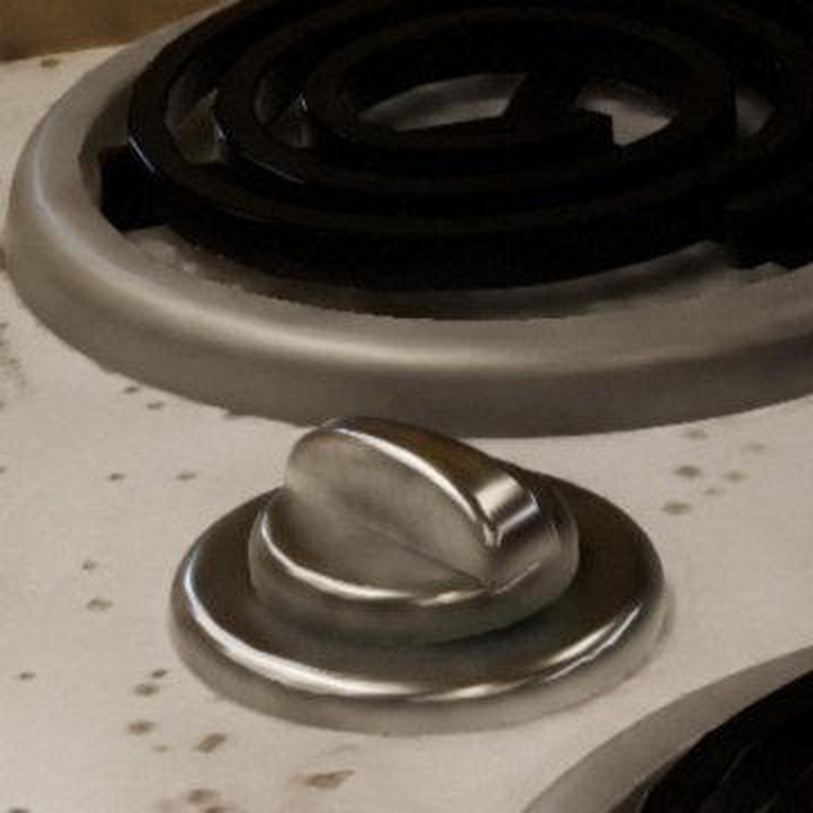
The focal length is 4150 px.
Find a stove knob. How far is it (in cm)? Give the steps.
Position in the image: (484, 558)
Endpoints: (383, 643), (451, 438)
Size in the image = sqrt((451 - 383)^2 + (643 - 438)^2) = 216 px
True size: about 2.4 cm
Depth = focal length * true size / size in the image = 4150 * 2.4 / 216 = 46.1 cm
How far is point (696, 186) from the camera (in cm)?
50.9
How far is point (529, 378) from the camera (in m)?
0.485
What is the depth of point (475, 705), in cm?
42.7
